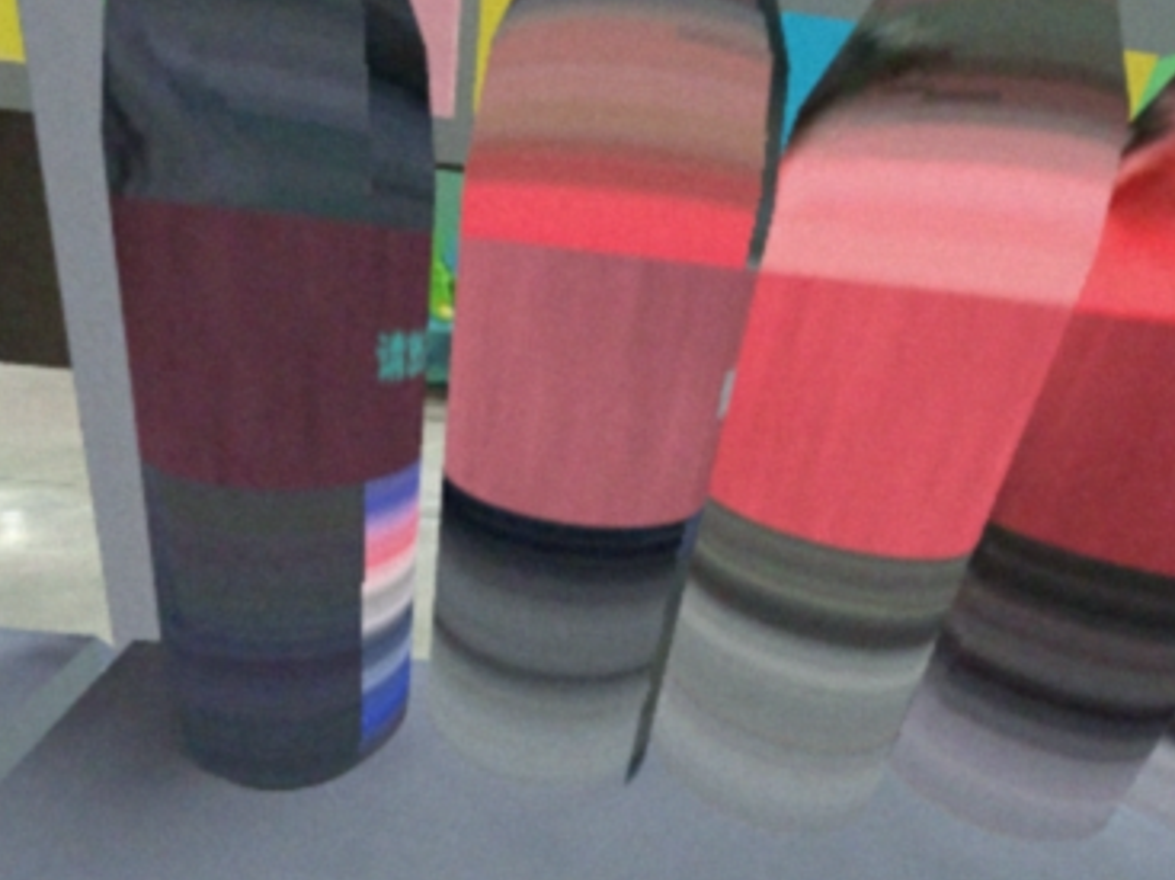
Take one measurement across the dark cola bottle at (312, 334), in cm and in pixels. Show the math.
True size ≈ 8.6 cm
Edges: (125, 334), (428, 334)
Size in the image = 428 - 125 = 303 px
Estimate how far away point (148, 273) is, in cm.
17.2
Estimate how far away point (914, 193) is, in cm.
16.6
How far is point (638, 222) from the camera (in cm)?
16.1
